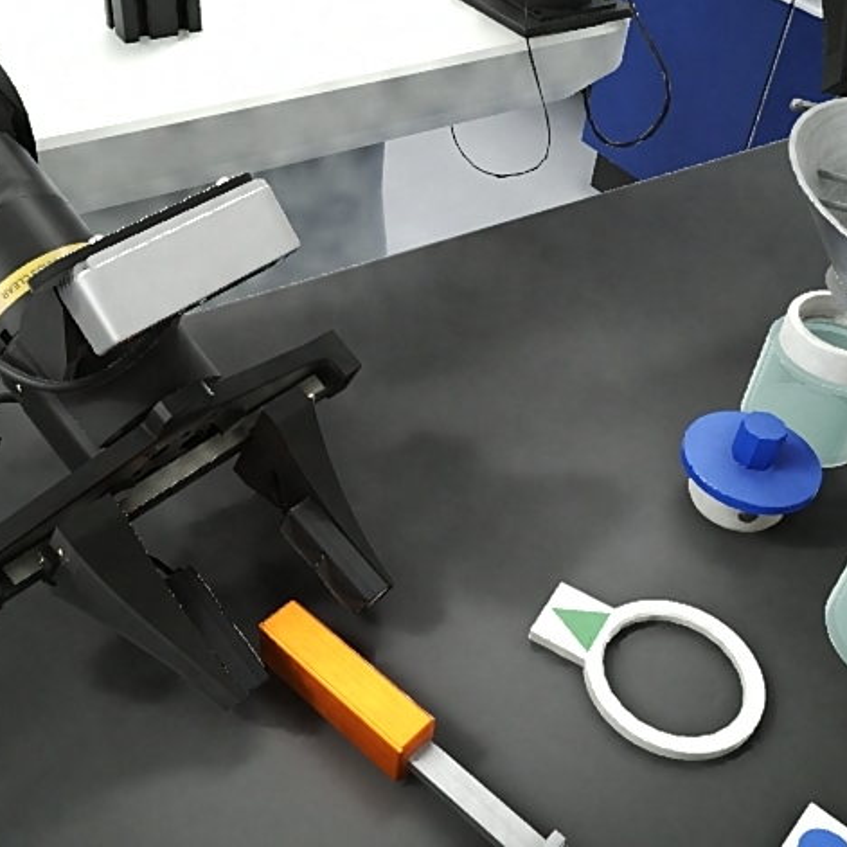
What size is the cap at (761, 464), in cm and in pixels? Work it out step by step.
True span ≈ 5.0 cm
Opposite edges: (689, 484), (812, 451)
Apparent span = √((812 - 689)² + (484 - 451)²) = 127 px
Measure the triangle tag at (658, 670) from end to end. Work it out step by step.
True span ≈ 7.9 cm
Opposite edges: (551, 599), (751, 732)
Apparent span = √((751 - 551)² + (732 - 599)²) = 240 px
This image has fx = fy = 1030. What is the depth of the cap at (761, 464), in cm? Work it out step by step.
Distance from the camera = focal length · true span / apparent span = 1030 · 5.0 / 127 = 40.6 cm
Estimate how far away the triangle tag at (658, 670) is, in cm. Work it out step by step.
Distance from the camera = focal length · true span / apparent span = 1030 · 7.9 / 240 = 33.9 cm
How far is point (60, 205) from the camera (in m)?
0.357
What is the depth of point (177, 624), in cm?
31.5
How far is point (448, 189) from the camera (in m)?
2.139
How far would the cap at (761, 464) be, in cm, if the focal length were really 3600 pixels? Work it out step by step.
Distance from the camera = focal length · true span / apparent span = 3600 · 5.0 / 127 = 141.7 cm
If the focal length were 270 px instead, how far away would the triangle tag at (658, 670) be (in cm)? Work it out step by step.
Distance from the camera = focal length · true span / apparent span = 270 · 7.9 / 240 = 8.9 cm
